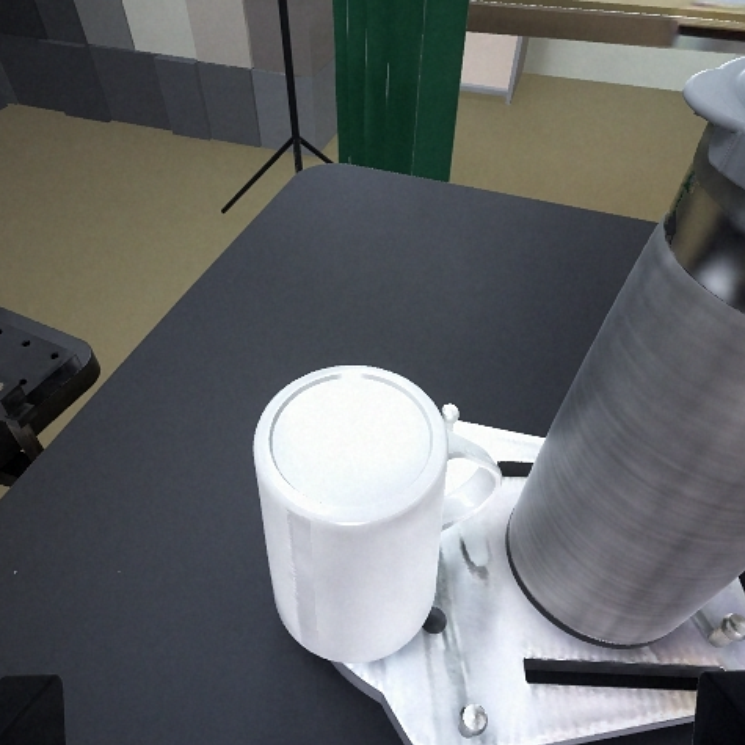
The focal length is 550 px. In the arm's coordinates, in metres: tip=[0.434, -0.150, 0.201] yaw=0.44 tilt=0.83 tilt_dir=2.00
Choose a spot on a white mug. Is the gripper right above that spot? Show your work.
White mug: at (391, 502)
Going straight down, the gripper lands: below the picture
Error right in the picture ≈ 0.005 m
Error up in the picture ≈ 0.064 m
Picture right, in the arm's axes = (cos(yaw), sin(yaw)) = (cos(0.44), sin(0.44)) = (0.905, 0.426)
Picture up, in the arm's axes = (-sin(yaw), cos(yaw)) = (-0.426, 0.905)
Move = error right * picture right + error up * picture up = 0.005 * (0.905, 0.426) + 0.064 * (-0.426, 0.905) = (-0.023, 0.060) m
Goal = tip + move = (0.434, -0.150) + (-0.023, 0.060) = (0.411, -0.090) m
Distance to move = sqrt((-0.023)^2 + 0.060^2) = 0.064 m
Lined up (within 0.02 m)? 0.064 >= 0.02, so no
